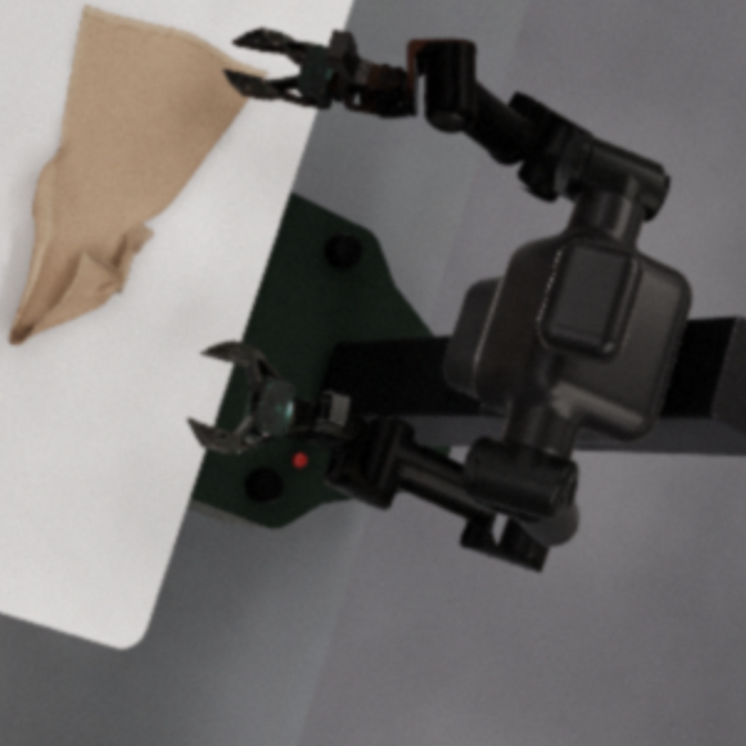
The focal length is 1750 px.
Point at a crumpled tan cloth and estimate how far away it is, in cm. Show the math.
Location: (164, 95)
Edge pixels: (106, 304), (179, 29)
Apparent span = sqrt((179 - 106)**2 + (304 - 29)**2) = 285 px
Physical span ~ 44.3 cm
Distance from the camera = focal length * physical span / apparent span = 1750 * 44.3 / 285 = 272.0 cm
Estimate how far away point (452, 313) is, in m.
3.85
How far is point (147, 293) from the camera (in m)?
2.63
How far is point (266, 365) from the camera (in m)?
2.52
